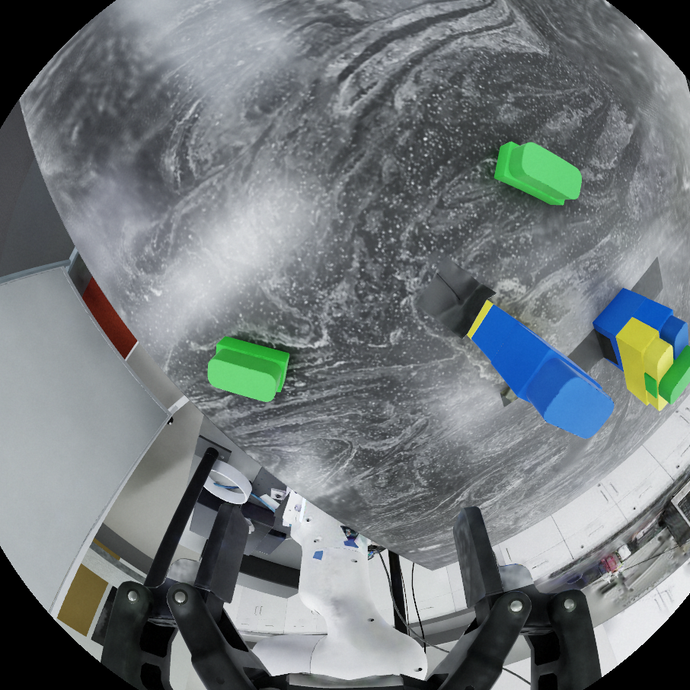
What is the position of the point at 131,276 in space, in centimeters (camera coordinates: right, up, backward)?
(-21.2, 6.6, -22.4)

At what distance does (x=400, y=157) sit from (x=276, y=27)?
0.556 feet

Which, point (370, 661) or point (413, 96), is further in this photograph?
point (370, 661)

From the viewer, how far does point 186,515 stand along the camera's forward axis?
390 mm

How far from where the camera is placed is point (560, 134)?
0.507 feet

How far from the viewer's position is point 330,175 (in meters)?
0.190

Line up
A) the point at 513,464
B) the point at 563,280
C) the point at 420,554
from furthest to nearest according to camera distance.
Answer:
the point at 420,554
the point at 513,464
the point at 563,280

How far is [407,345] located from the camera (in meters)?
0.245

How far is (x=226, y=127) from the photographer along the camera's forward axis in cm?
17.2

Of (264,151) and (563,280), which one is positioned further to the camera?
(563,280)

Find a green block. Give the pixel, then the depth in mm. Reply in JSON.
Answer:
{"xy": [247, 360], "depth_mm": 225}

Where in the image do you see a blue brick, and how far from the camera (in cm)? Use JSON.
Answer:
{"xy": [605, 333], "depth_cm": 21.1}

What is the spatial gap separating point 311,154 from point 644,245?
37.1 cm

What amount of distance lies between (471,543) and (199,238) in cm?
26.6

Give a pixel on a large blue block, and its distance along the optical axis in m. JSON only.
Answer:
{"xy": [490, 333], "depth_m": 0.177}

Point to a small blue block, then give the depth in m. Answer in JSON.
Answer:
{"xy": [670, 333], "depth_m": 0.136}

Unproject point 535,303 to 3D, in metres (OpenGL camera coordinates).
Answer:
(0.175, 0.038, -0.223)

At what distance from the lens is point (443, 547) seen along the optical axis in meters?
0.404

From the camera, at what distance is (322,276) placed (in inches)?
8.76

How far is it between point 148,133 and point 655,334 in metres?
0.498

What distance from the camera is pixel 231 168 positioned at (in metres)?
0.187
